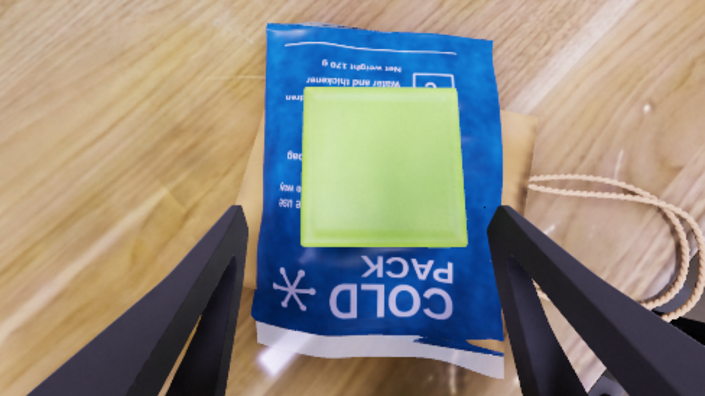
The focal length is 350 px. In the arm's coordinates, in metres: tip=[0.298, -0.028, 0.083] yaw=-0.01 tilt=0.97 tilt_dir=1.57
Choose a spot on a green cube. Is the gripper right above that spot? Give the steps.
Green cube: pixel (372, 153)
Going straight down, the gripper lands at: (360, 221)
Error right in the picture ≈ 0.002 m
Error up in the picture ≈ 0.021 m
Picture right, in the arm's axes = (cos(yaw), sin(yaw)) = (cos(-0.01), sin(-0.01)) = (1.000, -0.010)
Picture up, in the arm's axes = (-sin(yaw), cos(yaw)) = (0.010, 1.000)
Move = error right × picture right + error up × picture up = 0.002 × (1.000, -0.010) + 0.021 × (0.010, 1.000) = (0.002, 0.021) m
New position = tip + move = (0.298, -0.028) + (0.002, 0.021) = (0.300, -0.007) m
Distance to move = √(0.002² + 0.021²) = 0.021 m
Lined up (within 0.02 m)? 0.021 ≥ 0.02, so no
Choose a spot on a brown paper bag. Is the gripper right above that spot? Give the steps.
Brown paper bag: pixel (513, 122)
Going straight down, the gripper lands at: (360, 221)
Error right in the picture ≈ 0.082 m
Error up in the picture ≈ 0.053 m
Picture right, in the arm's axes = (cos(yaw), sin(yaw)) = (cos(-0.01), sin(-0.01)) = (1.000, -0.010)
Picture up, in the arm's axes = (-sin(yaw), cos(yaw)) = (0.010, 1.000)
Move = error right × picture right + error up × picture up = 0.082 × (1.000, -0.010) + 0.053 × (0.010, 1.000) = (0.083, 0.052) m
New position = tip + move = (0.298, -0.028) + (0.083, 0.052) = (0.381, 0.024) m
Distance to move = √(0.083² + 0.052²) = 0.098 m
Lined up (within 0.02 m)? 0.098 ≥ 0.02, so no
